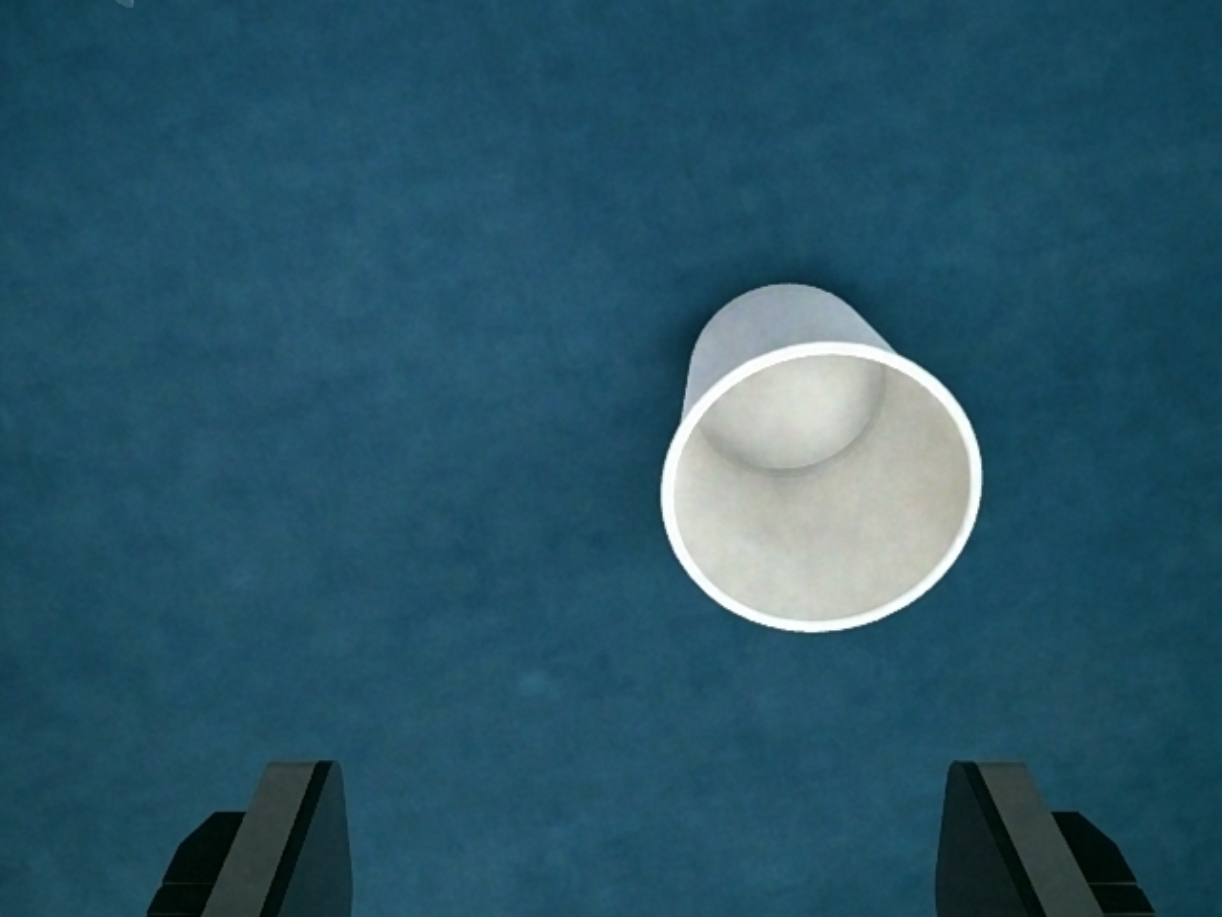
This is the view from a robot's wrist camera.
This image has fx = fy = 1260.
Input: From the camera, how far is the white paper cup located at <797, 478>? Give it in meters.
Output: 0.367 meters
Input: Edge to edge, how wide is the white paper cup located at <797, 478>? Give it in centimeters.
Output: 7.8 centimeters
